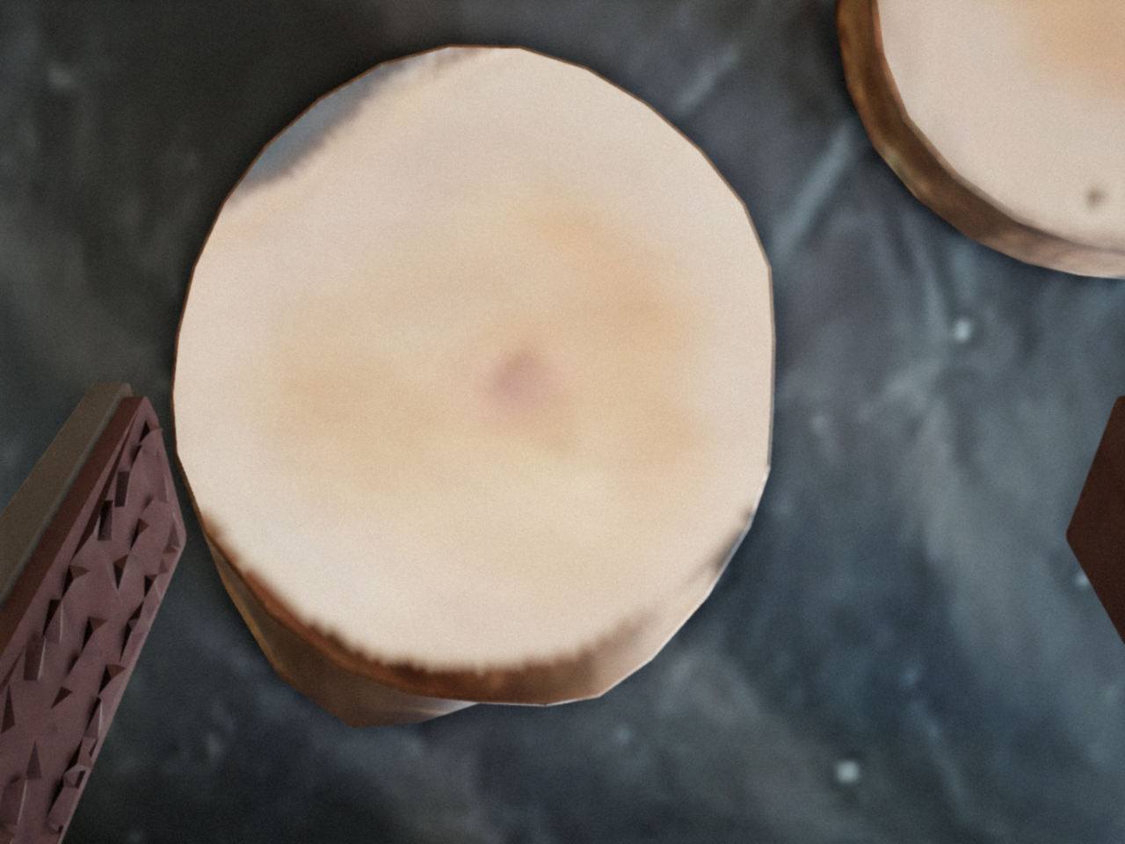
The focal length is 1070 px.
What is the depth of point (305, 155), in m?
0.14
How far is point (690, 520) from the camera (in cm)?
14.1
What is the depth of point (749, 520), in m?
0.14
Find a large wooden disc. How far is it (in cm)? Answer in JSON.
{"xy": [463, 447], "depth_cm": 14.1}
